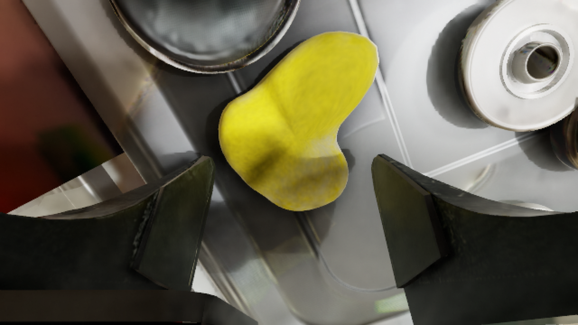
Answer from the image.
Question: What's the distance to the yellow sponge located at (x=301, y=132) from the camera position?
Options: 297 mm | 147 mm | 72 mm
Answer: 147 mm

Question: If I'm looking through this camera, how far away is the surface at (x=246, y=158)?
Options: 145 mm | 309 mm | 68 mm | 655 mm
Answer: 145 mm

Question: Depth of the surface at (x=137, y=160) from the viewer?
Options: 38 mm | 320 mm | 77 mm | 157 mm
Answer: 157 mm

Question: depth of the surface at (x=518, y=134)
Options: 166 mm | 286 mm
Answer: 166 mm

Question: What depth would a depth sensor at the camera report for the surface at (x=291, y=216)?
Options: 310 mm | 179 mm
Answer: 179 mm

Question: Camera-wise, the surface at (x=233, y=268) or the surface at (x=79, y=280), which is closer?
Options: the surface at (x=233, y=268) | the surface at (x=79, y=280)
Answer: the surface at (x=79, y=280)

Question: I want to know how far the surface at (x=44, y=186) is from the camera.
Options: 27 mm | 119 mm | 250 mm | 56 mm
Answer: 119 mm

